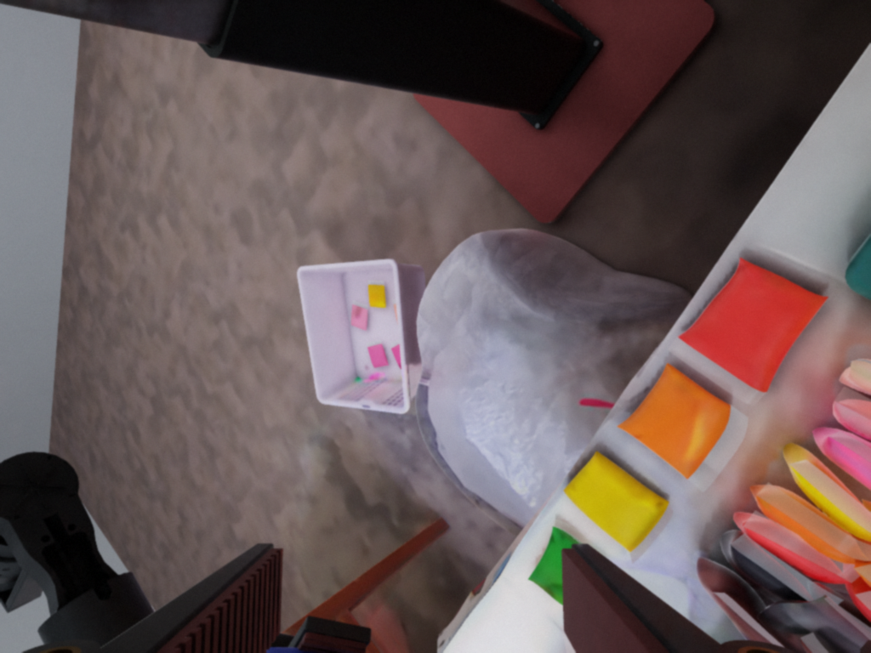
Camera view: the red bag seen at column 748, row 332 left or right of the gripper? Answer in a sentence. -> It's right for the red bag seen at column 748, row 332.
What's the forward offset of the yellow bag seen at column 594, row 492 from the fingertips along the tool axis? Tell me briefly. -> Still 25.5 centimeters.
How far forward until the jaws are level with the red bag seen at column 748, row 332? Tell me briefly. -> About 16.1 centimeters along the axis.
Suppose you drive the end effector forward by 40 centimeters. Would you still come up short of the orange bag seen at column 688, row 420? Yes or no? -> No
Is pixel column 323, row 623 less than 3 centimeters from the gripper's fingertips? Yes or no? -> No
Should the jaws be shifted right to match up with the yellow bag seen at column 594, row 492? Yes or no? -> Yes
Where does the orange bag seen at column 688, row 420 sit laterally compared with the fingertips? Tell me briefly. -> Around 16.3 centimeters to the right.
